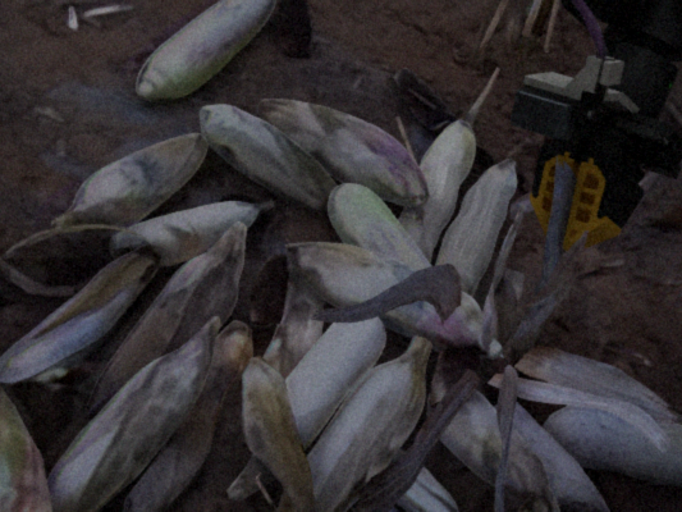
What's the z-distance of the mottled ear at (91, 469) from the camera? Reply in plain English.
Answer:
I'd say 148 centimetres.
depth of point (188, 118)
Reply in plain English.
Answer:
Approximately 188 centimetres.
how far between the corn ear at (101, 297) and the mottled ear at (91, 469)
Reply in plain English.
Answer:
Roughly 21 centimetres.
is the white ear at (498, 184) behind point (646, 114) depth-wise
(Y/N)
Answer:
Y
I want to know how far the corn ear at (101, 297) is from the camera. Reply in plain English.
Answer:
Looks like 163 centimetres.
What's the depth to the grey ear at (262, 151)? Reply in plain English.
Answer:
Depth: 178 centimetres.
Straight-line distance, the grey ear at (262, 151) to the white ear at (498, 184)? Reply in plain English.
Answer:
That's roughly 24 centimetres.
